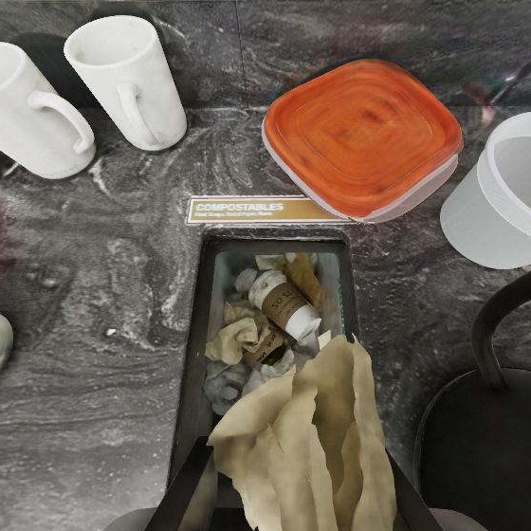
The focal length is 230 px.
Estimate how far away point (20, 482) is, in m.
0.17
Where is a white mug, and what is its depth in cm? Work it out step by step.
Location: (126, 83)
Edge pixels: (101, 105), (164, 57)
Apparent size = √((164 − 101)² + (105 − 57)²) = 79 px
Real size ≈ 7.6 cm
Distance from the camera = focal length × real size ÷ apparent size = 230 × 7.6 ÷ 79 = 22.1 cm
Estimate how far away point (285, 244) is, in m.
0.25
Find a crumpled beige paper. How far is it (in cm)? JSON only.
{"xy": [282, 471], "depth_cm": 6.0}
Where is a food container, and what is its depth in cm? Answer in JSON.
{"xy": [420, 188], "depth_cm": 19.9}
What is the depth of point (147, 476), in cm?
16.5
